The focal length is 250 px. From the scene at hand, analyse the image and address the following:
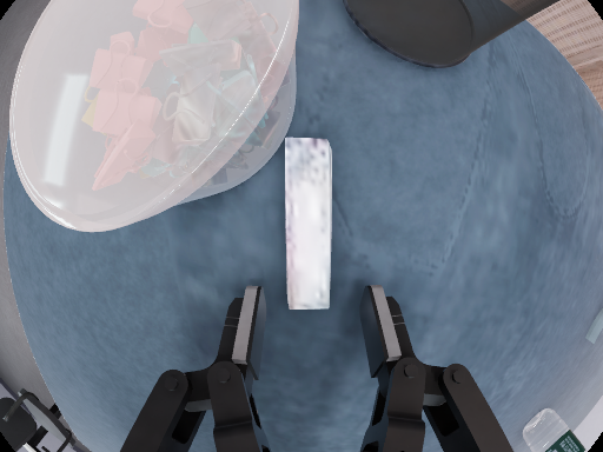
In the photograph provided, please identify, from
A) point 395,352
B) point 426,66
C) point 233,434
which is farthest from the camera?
point 426,66

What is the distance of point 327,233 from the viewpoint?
111 millimetres

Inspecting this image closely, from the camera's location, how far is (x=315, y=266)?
0.114 metres

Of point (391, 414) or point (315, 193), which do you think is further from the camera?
point (315, 193)

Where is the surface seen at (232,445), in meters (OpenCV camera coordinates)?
(-0.019, 0.060, 0.048)

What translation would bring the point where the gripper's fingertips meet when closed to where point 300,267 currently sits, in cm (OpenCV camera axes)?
(-0.6, -1.7, 0.5)

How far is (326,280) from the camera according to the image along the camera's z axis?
11.6 cm

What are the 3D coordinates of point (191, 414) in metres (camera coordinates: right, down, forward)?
(-0.043, 0.073, 0.072)

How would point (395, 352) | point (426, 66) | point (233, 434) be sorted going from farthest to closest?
1. point (426, 66)
2. point (395, 352)
3. point (233, 434)

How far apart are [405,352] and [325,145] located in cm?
9.0

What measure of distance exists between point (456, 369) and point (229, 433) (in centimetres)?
7.8

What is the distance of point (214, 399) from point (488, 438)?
9.2 cm

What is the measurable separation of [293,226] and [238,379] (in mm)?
67

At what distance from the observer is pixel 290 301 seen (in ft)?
0.388

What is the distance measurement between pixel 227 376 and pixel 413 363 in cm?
6.4

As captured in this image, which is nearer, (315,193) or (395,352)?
(395,352)

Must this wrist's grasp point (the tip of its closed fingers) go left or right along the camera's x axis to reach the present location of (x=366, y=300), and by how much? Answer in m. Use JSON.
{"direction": "right", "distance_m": 0.023}

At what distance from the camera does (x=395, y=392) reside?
0.214 ft

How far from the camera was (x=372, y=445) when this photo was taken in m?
0.064

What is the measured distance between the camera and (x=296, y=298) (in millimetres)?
118

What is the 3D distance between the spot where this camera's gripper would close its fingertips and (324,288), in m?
0.011

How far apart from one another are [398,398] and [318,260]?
0.068 metres

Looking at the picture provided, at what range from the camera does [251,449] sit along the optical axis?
1.90 inches

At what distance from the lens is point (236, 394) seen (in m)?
0.066

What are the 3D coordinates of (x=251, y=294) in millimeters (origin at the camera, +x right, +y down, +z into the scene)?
(-21, 29, 101)

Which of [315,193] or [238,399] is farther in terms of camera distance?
[315,193]

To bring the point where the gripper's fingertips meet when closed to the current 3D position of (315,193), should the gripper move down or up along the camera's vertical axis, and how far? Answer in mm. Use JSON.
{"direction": "up", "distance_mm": 50}
